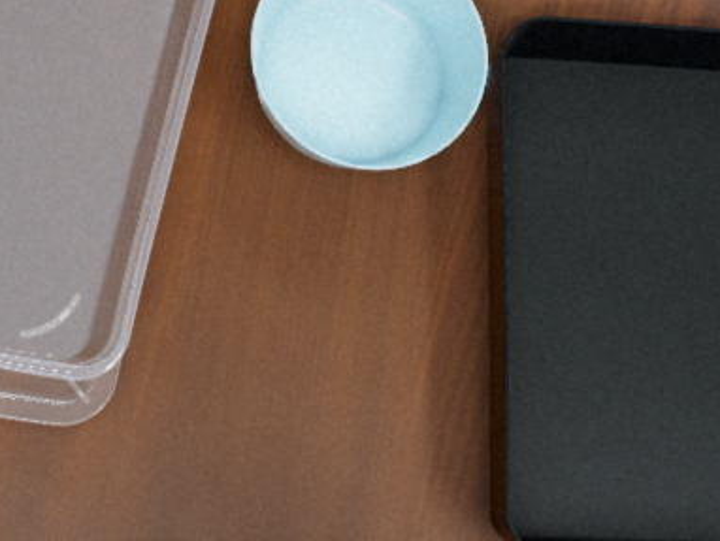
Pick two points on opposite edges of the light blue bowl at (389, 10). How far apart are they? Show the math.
Physical size ≈ 11.8 cm
Edge pixels: (251, 52), (488, 52)
Apparent size = 488 − 251 = 237 px
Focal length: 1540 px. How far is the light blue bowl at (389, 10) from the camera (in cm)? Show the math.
Distance = focal length × physical size ÷ apparent size = 1540 × 11.8 ÷ 237 = 76.7 cm
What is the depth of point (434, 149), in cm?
74.7
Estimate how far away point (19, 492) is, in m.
0.738
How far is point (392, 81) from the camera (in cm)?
79.9
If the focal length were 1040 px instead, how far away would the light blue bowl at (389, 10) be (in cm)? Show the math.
Distance = focal length × physical size ÷ apparent size = 1040 × 11.8 ÷ 237 = 51.8 cm
